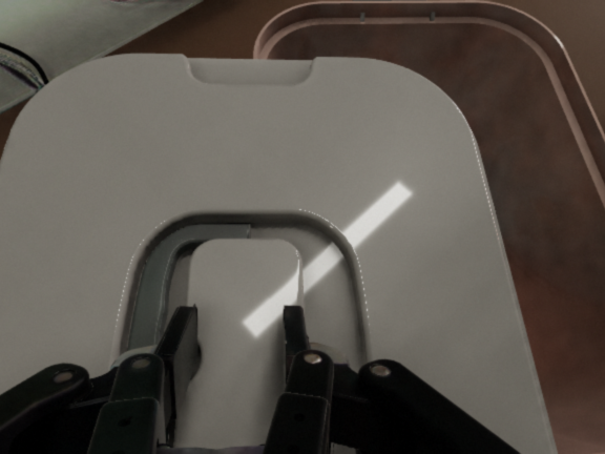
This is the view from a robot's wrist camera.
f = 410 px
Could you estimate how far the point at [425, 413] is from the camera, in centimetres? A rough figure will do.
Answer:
10 cm
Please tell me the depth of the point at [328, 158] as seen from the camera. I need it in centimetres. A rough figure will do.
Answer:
20 cm
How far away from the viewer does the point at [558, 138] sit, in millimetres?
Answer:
306 mm
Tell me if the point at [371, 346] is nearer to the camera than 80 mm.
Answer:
no
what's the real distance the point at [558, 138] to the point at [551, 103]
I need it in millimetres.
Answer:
28 mm
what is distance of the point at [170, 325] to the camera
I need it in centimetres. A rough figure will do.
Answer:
14 cm
